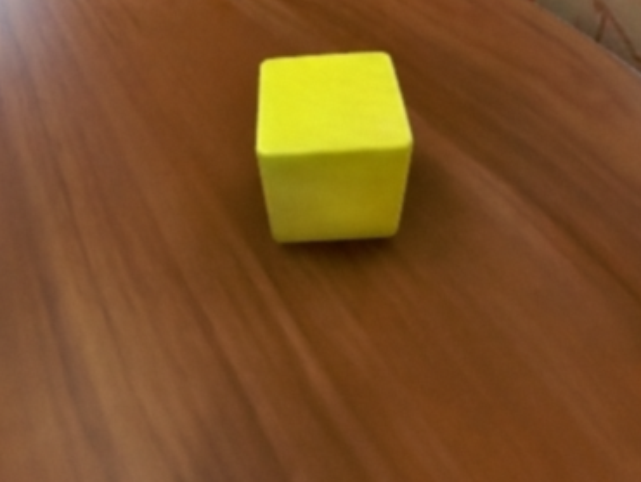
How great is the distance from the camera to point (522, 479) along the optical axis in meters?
0.079

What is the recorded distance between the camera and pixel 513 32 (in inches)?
5.99

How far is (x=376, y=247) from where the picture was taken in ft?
0.352

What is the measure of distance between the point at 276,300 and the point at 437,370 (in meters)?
0.036

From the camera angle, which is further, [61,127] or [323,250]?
[61,127]

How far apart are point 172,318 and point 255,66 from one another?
8.6 centimetres

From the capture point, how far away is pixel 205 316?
9.8 centimetres

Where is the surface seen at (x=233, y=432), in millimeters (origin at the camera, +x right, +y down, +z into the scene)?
(-15, 37, 85)

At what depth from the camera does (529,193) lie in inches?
4.51

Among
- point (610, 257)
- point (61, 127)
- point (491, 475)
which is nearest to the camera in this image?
point (491, 475)

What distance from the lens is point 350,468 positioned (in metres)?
0.082

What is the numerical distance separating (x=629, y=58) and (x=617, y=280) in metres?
0.110

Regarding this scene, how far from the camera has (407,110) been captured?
131mm

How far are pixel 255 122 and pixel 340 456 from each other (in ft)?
0.292

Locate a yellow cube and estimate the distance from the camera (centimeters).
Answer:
[323, 170], 8.7 centimeters

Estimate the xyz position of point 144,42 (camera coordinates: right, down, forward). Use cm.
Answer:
(-6.2, -7.2, 15.4)

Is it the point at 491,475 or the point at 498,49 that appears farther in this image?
the point at 498,49

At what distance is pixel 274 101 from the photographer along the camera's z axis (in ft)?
0.293
